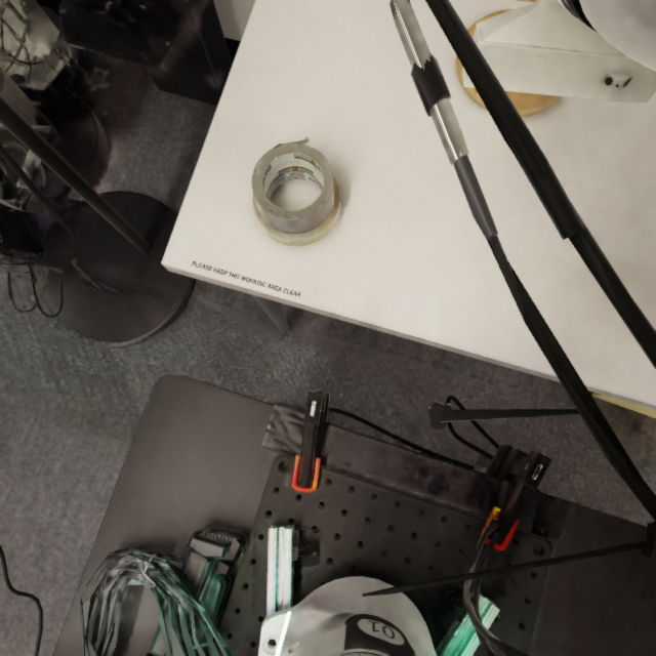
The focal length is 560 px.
Seen from the camera, the grey tape roll at pixel x=311, y=218 lies at a depth of 0.684 m.
In this image, the depth of the beige tape roll at pixel x=333, y=216 is roughly 0.725 m.
Of the point at x=580, y=565 and the point at x=580, y=467, the one sitting further away is the point at x=580, y=467.
Relative to the camera, the point at x=499, y=105 sits at a depth of 0.076 m.
